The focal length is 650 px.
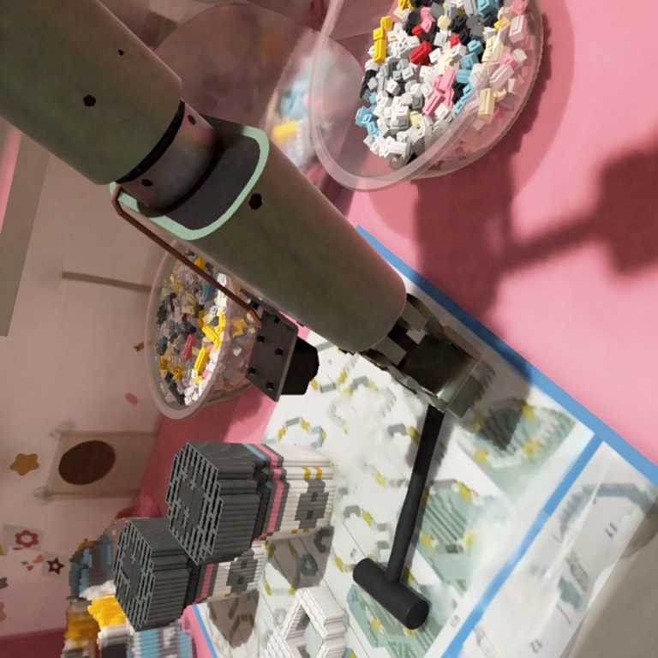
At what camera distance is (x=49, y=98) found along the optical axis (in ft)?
0.61

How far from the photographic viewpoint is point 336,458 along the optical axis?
465 mm

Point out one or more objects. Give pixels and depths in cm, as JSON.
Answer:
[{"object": "black hammer", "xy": [398, 600], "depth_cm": 37.7}, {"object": "hollow toy brick structure", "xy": [224, 496], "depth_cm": 38.9}]

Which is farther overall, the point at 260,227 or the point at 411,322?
the point at 411,322

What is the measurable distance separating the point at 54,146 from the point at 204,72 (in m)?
0.32

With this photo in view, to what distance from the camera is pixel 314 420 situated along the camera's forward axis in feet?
1.61

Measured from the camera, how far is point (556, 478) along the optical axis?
1.064 ft

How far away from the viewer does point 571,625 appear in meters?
0.31

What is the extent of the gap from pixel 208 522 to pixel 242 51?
33.4 centimetres

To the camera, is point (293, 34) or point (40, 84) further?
point (293, 34)

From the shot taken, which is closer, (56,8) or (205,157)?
(56,8)

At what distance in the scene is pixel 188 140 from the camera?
0.22 meters

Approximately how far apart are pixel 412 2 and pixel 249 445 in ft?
1.00

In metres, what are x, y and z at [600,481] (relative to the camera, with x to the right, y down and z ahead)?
(0.127, 0.071, 0.306)

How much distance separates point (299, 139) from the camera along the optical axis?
0.46 metres

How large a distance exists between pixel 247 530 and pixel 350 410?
0.363 ft

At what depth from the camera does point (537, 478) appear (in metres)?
0.33

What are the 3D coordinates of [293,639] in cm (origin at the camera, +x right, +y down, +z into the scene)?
(-2.5, 22.2, 46.5)
